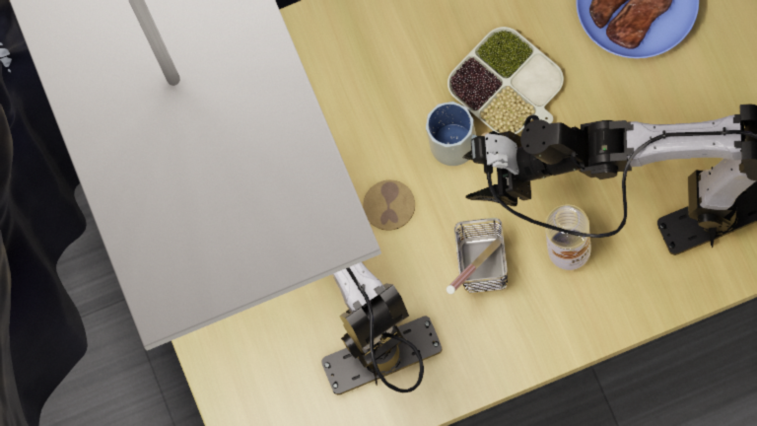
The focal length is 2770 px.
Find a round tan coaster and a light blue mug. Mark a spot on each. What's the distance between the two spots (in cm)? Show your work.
Round tan coaster: pixel (378, 206), depth ≈ 478.9 cm
Light blue mug: pixel (458, 123), depth ≈ 481.3 cm
Gap across the image ≈ 20.1 cm
Depth gap = 481.3 - 478.9 = 2.4 cm
Total distance = √(gap across the image² + depth gap²) = √(20.1² + 2.4²) = 20.2 cm
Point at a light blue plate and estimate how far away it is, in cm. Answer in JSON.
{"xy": [672, 27], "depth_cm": 483.6}
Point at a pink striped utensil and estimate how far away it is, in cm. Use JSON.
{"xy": [470, 267], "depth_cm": 464.0}
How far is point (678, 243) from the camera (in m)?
4.709
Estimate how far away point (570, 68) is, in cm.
483.7
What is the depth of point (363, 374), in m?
4.691
